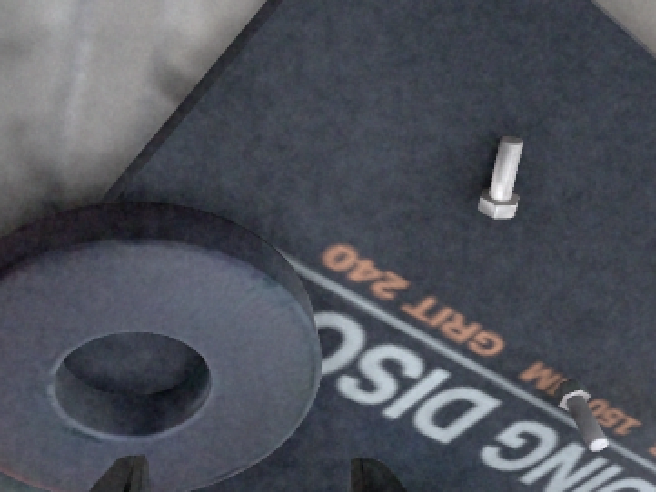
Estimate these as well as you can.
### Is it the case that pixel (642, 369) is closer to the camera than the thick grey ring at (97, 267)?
Nope.

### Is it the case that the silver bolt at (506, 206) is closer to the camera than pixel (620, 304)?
Yep.

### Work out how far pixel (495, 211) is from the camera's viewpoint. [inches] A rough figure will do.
8

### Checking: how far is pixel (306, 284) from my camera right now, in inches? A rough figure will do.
8

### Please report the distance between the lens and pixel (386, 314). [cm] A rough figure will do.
22

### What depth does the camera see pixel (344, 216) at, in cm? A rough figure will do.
20

